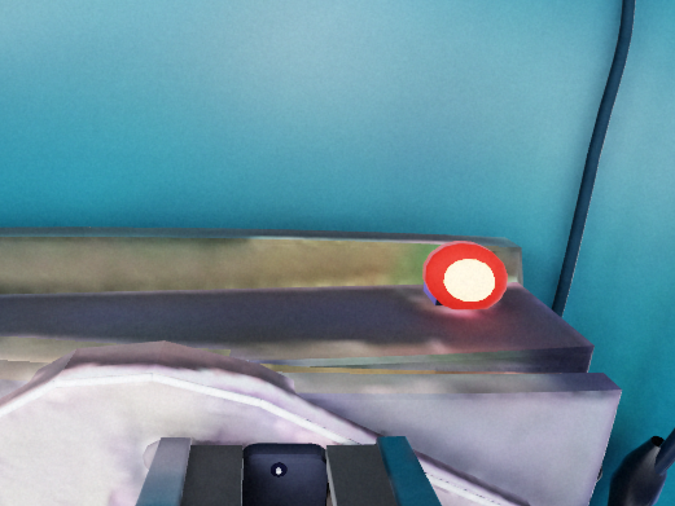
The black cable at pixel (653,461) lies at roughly 16.2 centimetres from the camera.
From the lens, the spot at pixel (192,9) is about 14.7 centimetres away.
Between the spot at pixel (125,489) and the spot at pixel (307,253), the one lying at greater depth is the spot at pixel (307,253).
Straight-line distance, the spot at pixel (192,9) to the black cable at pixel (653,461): 18.0 centimetres.
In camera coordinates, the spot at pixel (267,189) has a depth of 16.2 centimetres.
